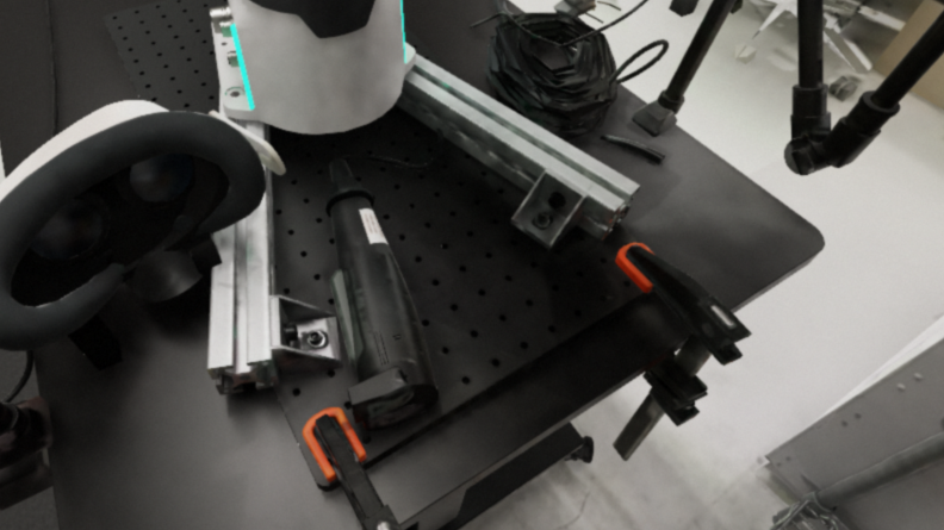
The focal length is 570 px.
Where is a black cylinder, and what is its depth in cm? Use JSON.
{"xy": [398, 354], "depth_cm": 35.7}
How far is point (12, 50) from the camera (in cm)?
65.4
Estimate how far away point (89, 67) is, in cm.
63.5
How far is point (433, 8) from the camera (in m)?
0.73
